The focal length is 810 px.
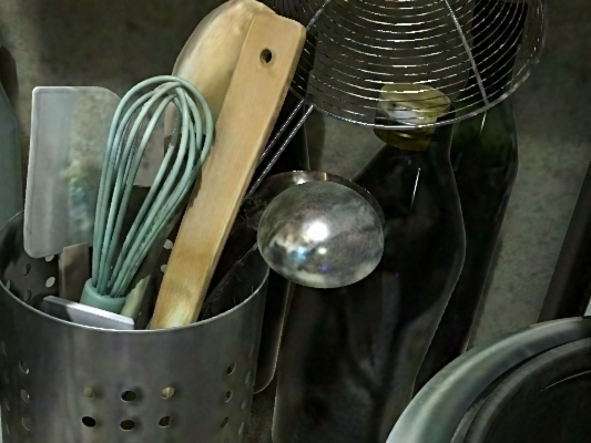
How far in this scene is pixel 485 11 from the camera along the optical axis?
17.40 inches

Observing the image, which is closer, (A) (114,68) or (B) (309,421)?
(B) (309,421)

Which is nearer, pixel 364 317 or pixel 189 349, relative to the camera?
pixel 189 349

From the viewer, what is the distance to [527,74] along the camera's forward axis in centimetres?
39.9

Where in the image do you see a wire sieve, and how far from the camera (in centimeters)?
(375,125), 39.2 centimeters

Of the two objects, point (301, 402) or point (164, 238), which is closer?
point (164, 238)

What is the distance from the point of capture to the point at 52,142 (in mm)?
363

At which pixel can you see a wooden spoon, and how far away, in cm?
(174, 305), 37.8 cm

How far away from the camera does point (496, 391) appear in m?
0.254

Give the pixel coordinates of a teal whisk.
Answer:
[114, 287]

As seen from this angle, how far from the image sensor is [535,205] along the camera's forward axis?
0.574 metres

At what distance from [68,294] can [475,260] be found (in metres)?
0.242

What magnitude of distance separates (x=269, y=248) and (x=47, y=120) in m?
0.112

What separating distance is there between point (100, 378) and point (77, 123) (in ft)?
0.389

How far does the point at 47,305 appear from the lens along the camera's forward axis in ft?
1.047

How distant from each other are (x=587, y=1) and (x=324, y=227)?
0.888ft

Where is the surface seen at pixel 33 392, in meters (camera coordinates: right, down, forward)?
(-0.106, 0.070, 0.333)

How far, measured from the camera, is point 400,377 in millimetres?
452

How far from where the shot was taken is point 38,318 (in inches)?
12.30

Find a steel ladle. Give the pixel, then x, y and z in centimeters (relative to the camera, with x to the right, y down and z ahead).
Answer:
[297, 230], at (0.1, 0.4, 34.6)

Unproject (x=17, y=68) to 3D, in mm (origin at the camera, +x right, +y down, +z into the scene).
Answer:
(-173, -96, 511)
